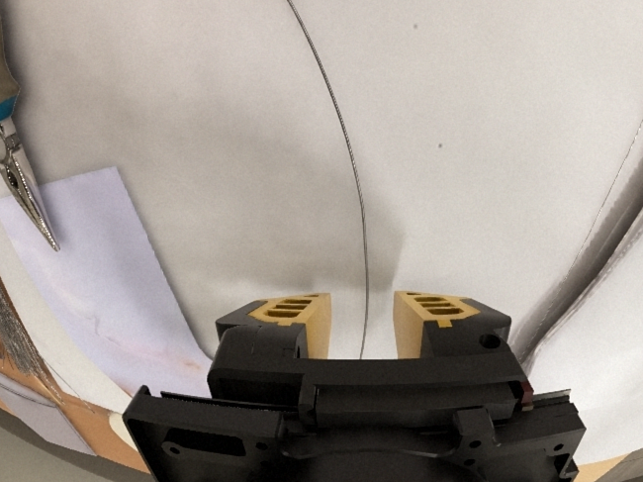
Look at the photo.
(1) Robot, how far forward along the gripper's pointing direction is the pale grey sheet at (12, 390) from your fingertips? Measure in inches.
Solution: 2.4
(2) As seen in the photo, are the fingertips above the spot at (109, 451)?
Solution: yes
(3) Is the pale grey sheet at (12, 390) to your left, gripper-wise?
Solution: yes
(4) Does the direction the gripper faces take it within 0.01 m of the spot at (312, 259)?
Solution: no
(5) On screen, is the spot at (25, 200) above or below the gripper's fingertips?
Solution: above
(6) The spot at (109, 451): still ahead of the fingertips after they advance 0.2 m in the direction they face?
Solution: no
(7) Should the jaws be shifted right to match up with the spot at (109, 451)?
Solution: no
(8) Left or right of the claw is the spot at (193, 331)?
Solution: left
